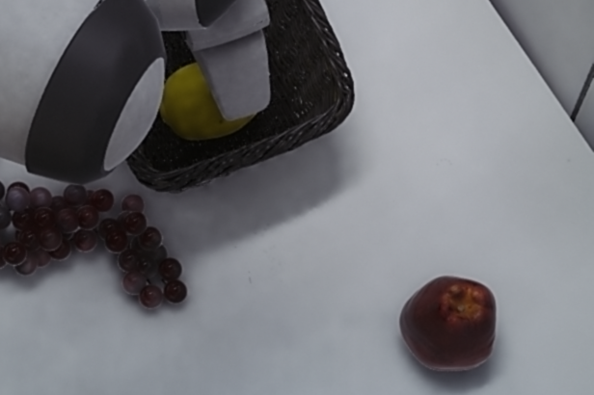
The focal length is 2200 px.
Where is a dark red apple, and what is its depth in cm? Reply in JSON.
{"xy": [428, 325], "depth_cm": 168.4}
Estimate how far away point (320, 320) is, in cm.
175.6
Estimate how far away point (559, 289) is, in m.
1.767
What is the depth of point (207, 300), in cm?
176.2
